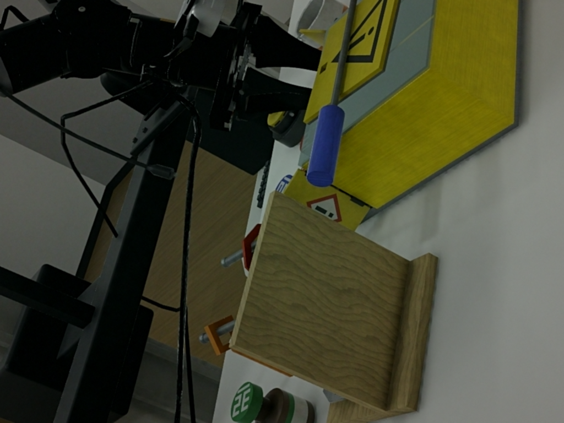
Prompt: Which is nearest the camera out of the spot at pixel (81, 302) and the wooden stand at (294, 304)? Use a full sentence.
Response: Weighing the spot at pixel (81, 302) against the wooden stand at (294, 304) for camera distance, the nearer is the wooden stand at (294, 304).

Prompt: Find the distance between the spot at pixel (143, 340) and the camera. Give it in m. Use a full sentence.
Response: The scene depth at the spot at pixel (143, 340) is 1.228 m.

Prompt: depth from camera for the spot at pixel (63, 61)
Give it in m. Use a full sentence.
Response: The spot at pixel (63, 61) appears at a camera distance of 0.782 m.

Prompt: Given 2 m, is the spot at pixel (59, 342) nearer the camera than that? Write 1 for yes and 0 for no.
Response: 1

